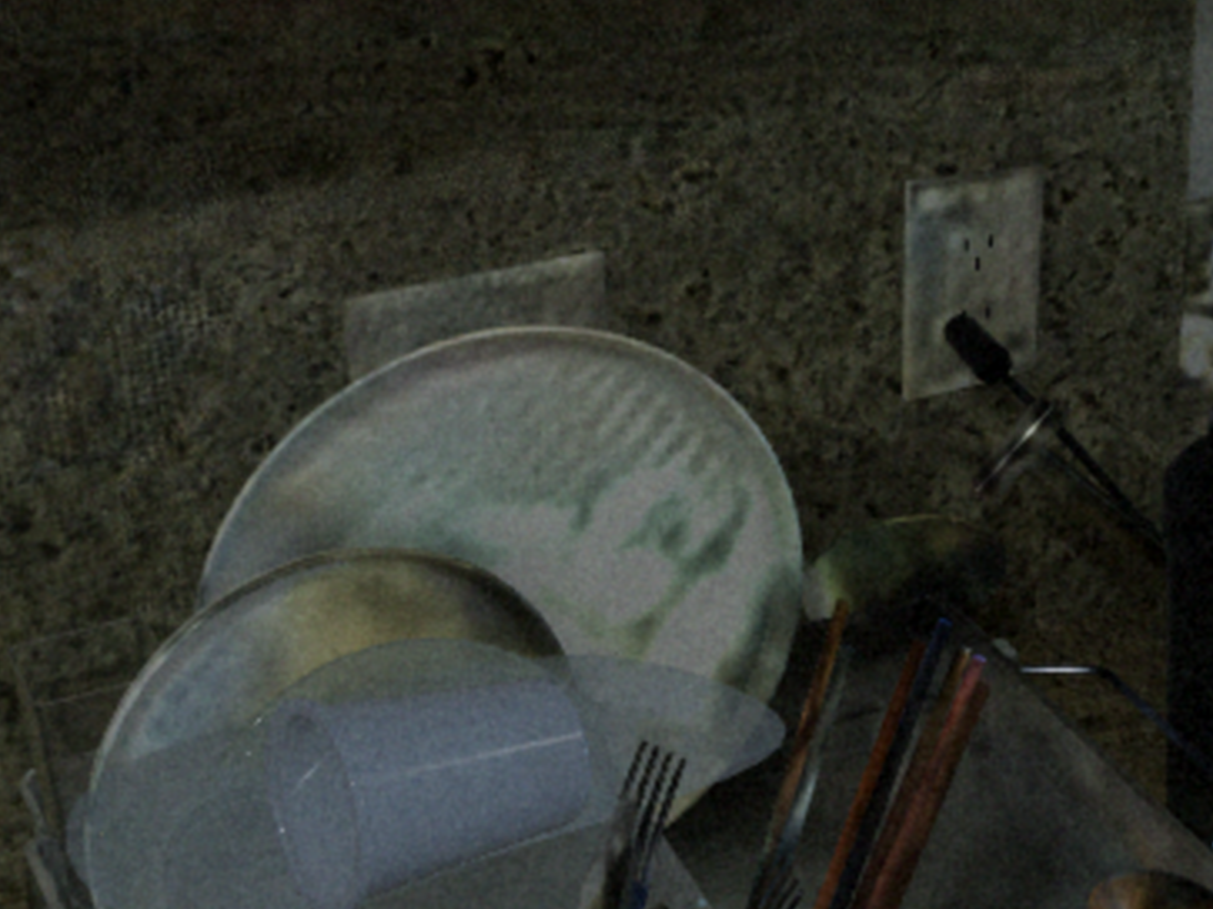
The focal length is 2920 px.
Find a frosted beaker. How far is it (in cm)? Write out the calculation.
Location: (452, 783)
Opposite edges: (271, 814), (590, 786)
Apparent span = √((590 - 271)² + (814 - 786)²) = 320 px
Real span ≈ 11.3 cm
Distance = focal length × real span / apparent span = 2920 × 11.3 / 320 = 103.1 cm
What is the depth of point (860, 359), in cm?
140.0
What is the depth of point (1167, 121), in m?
1.43
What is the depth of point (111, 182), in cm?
119.1
